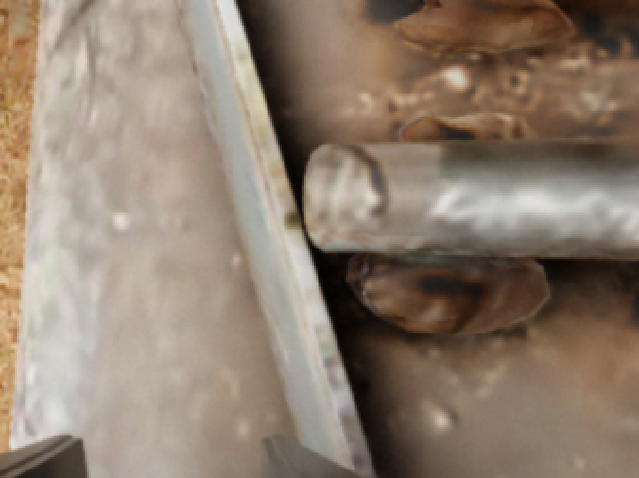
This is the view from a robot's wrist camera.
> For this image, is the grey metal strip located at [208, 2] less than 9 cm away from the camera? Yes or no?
No
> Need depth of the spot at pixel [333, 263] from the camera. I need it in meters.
0.130 m
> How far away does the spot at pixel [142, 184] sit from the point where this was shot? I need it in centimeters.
13.6 cm
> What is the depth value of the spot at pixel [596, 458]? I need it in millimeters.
120 mm
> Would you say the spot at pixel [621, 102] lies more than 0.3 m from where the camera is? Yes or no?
No
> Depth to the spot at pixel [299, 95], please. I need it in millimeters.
133 mm
